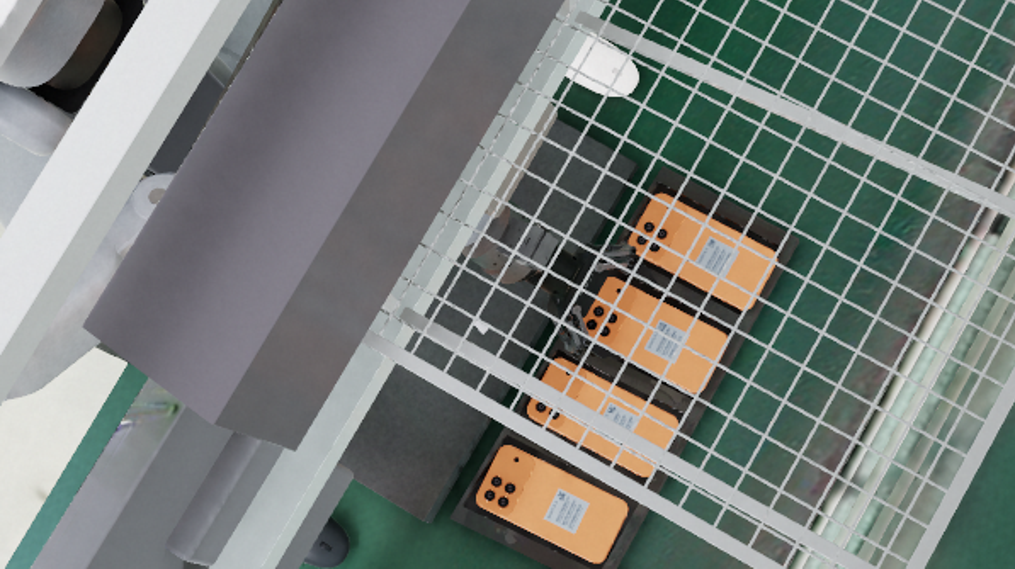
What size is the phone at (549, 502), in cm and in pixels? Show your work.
Physical span ~ 16.2 cm
Endpoints: (488, 472), (616, 536)
Apparent span = sqrt((616 - 488)**2 + (536 - 472)**2) = 143 px
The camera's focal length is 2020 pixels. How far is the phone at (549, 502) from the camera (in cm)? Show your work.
Distance from the camera = focal length * physical span / apparent span = 2020 * 16.2 / 143 = 228.8 cm
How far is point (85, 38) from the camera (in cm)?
223.8
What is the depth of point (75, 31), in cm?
218.1
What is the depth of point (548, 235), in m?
2.057
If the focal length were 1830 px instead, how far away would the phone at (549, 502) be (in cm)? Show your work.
Distance from the camera = focal length * physical span / apparent span = 1830 * 16.2 / 143 = 207.3 cm
